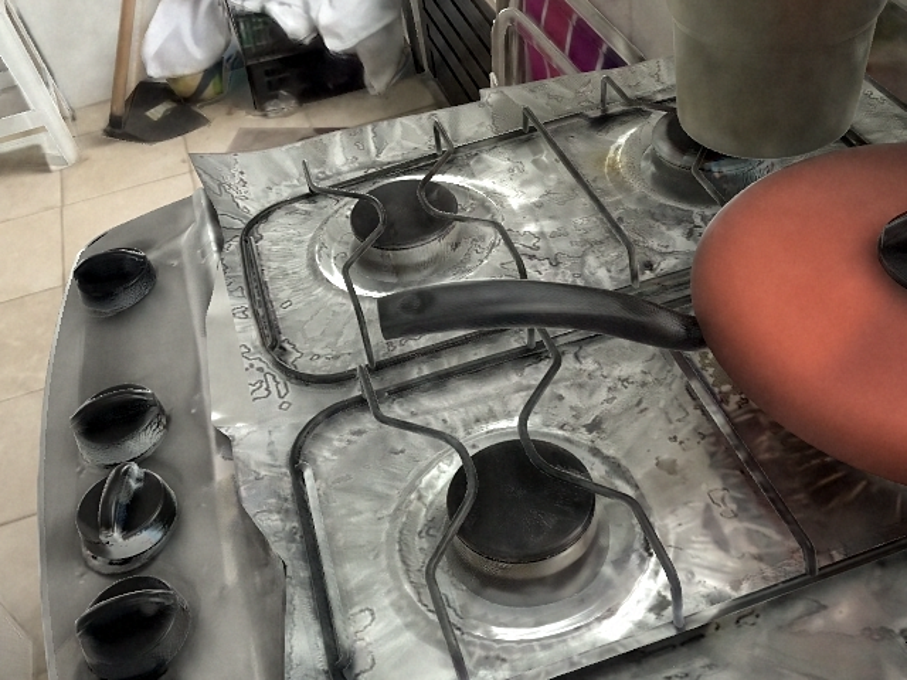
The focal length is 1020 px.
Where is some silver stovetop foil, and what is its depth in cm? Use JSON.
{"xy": [258, 180], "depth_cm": 72.7}
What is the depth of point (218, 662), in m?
0.472
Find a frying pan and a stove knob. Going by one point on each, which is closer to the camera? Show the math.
Frying pan: at (461, 310), depth ≈ 43.4 cm
Stove knob: at (121, 425), depth ≈ 57.2 cm
Compare the depths: 43.4 < 57.2
Answer: frying pan
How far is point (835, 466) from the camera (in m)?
0.492
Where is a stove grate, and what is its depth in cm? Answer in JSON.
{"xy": [330, 653], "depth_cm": 44.6}
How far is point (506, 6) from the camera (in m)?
1.554
